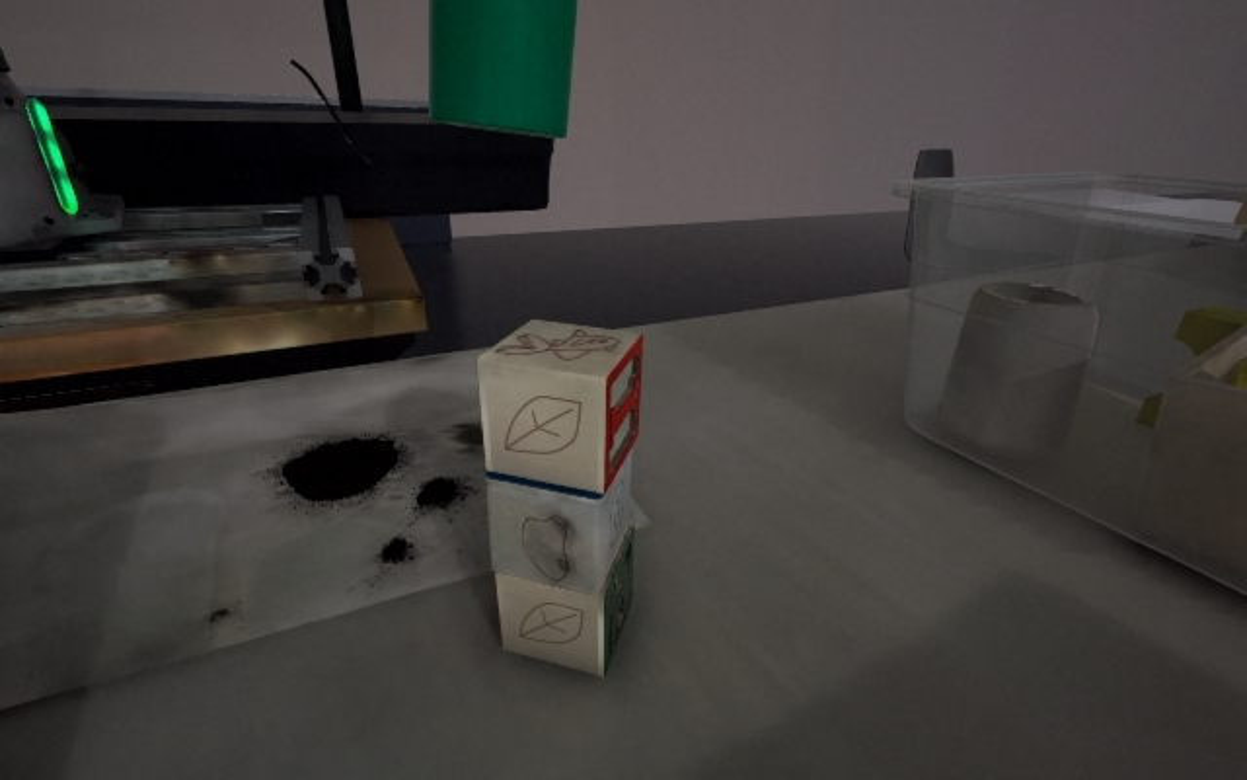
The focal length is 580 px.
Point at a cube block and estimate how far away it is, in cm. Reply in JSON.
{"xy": [538, 543], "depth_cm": 14.2}
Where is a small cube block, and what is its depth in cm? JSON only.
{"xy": [558, 613], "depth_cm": 15.1}
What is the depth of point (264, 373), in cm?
43.5
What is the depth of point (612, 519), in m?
0.146
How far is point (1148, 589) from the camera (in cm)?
19.3
